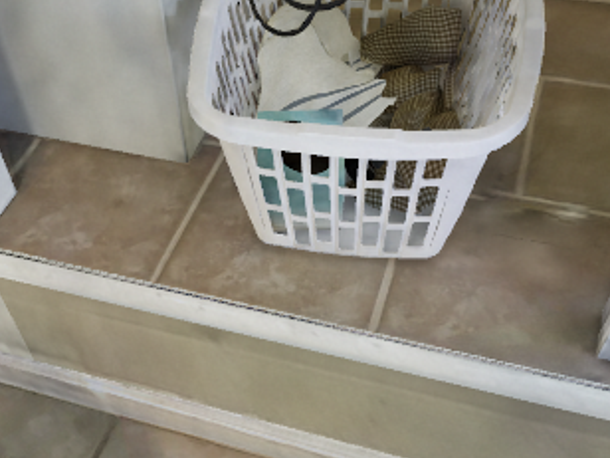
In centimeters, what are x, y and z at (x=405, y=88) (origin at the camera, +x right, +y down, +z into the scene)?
(15.9, -22.2, 125.2)

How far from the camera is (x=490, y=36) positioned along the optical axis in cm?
113.4

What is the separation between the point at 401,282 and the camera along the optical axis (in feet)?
3.315

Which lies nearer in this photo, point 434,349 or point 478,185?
point 434,349

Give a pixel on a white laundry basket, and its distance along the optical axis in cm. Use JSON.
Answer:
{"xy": [369, 234], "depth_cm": 106.9}

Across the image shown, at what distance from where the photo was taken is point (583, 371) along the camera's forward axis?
91.0cm

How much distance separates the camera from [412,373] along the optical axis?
0.958m

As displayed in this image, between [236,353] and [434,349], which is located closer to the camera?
[434,349]

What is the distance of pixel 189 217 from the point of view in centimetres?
110.1

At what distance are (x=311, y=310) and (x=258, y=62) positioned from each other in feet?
1.298

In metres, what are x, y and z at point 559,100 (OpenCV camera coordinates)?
(0.413, -0.204, 1.281)

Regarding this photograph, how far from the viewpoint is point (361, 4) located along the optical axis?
1309 mm

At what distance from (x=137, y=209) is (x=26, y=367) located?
0.406 m

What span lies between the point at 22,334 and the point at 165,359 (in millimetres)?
269

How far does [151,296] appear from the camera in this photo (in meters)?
1.013

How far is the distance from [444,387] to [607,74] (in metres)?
0.660

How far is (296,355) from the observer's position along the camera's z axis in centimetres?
103.1
